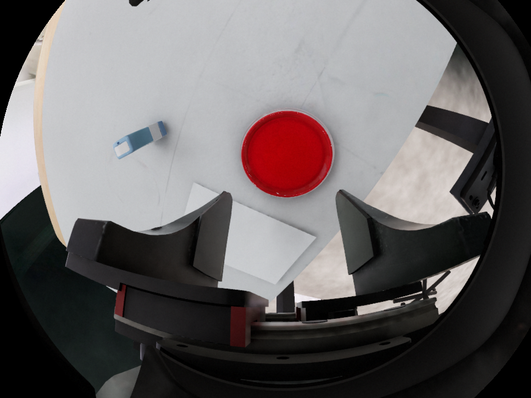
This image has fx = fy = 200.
Measure the gap from the fingertips to the spot at pixel (349,25).
0.153m
Along the approach axis only, how far from the fingertips to the spot at pixel (274,16)?
0.101m
Looking down the gripper's axis, how far ahead of the tips is the spot at pixel (315,42)?
0.090m
So is the spot at pixel (315,42) left of the fingers, or right of them?
right
Where does the spot at pixel (274,16) sit laterally compared with the fingertips?
left 0.006m
